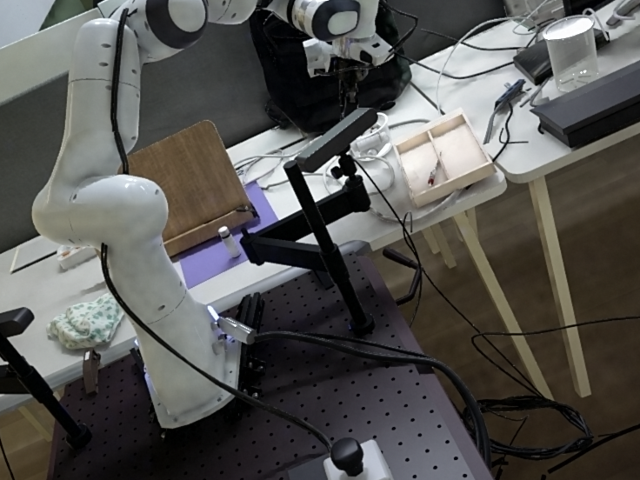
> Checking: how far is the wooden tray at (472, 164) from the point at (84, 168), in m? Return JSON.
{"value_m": 0.84}
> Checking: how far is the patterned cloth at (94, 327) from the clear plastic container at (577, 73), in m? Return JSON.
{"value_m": 1.22}
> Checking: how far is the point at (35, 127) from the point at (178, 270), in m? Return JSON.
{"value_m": 0.71}
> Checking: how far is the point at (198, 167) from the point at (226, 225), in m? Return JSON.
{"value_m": 0.15}
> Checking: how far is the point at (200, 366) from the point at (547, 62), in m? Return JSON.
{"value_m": 1.17}
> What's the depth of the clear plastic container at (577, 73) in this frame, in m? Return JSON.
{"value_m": 1.64}
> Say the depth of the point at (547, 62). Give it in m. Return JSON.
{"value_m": 1.77}
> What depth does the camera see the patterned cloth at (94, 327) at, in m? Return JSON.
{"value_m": 1.53}
